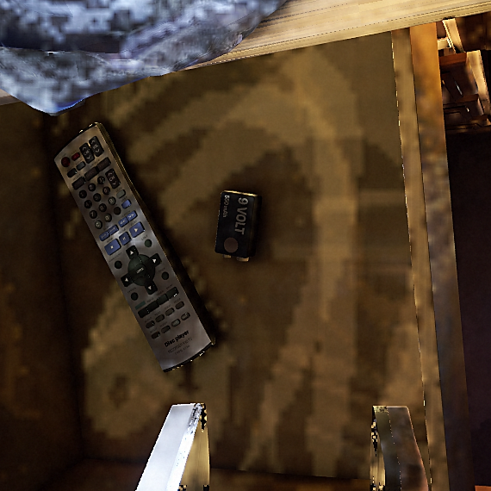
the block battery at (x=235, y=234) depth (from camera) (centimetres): 43
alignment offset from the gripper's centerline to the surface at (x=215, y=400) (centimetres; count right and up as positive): (-7, -17)
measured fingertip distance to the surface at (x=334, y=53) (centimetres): 34
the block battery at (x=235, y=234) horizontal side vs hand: left
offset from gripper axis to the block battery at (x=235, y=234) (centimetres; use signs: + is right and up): (-5, -4)
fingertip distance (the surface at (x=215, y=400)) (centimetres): 36
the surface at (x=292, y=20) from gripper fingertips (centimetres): 18
